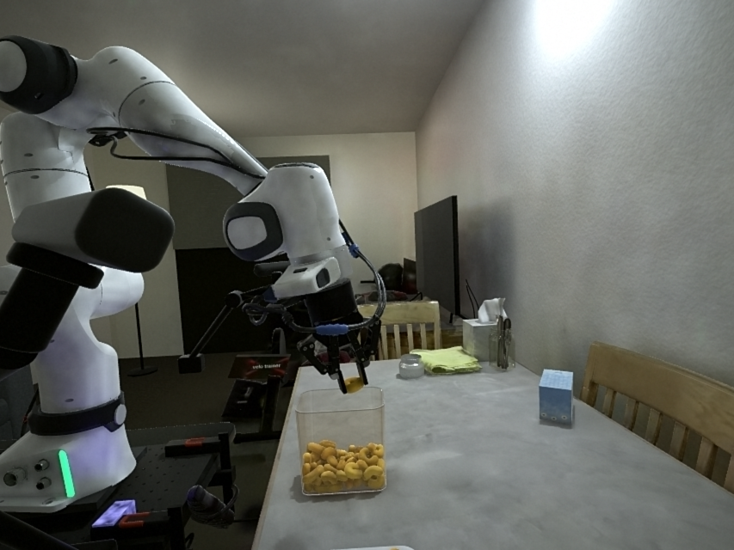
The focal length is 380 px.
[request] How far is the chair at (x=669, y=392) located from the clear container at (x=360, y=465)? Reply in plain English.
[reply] Just about 65.8 cm.
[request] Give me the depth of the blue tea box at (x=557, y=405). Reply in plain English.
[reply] About 85.5 cm.
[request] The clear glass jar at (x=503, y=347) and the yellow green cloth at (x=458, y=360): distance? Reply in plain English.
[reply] Just about 15.5 cm.
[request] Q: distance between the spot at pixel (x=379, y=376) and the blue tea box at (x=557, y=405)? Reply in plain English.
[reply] Somewhere around 53.6 cm.
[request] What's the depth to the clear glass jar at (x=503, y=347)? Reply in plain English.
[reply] 118.9 cm.
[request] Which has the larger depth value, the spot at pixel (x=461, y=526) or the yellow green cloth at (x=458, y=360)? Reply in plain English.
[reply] My answer is the yellow green cloth at (x=458, y=360).
